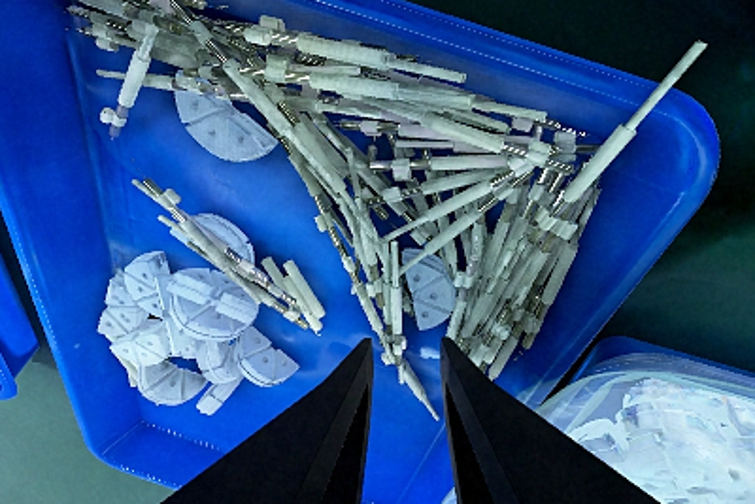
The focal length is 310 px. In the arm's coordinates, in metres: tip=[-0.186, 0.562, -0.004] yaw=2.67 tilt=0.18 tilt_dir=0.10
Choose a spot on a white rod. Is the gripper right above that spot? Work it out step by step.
White rod: at (399, 338)
Going straight down, the gripper lands at: (418, 287)
Gap right in the picture ~ -0.007 m
Gap up in the picture ~ -0.023 m
Picture right, in the arm's axes = (cos(yaw), sin(yaw)) = (cos(2.67), sin(2.67)) = (-0.891, 0.454)
Picture up, in the arm's axes = (-sin(yaw), cos(yaw)) = (-0.454, -0.891)
Move = gap right * picture right + gap up * picture up = -0.007 * (-0.891, 0.454) + (-0.023) * (-0.454, -0.891) = (0.017, 0.017) m
New position = tip + move = (-0.186, 0.562) + (0.017, 0.017) = (-0.169, 0.579) m
Length of the move = sqrt(0.017**2 + 0.017**2) = 0.024 m
Lined up (within 0.02 m)? 0.024 >= 0.02, so no
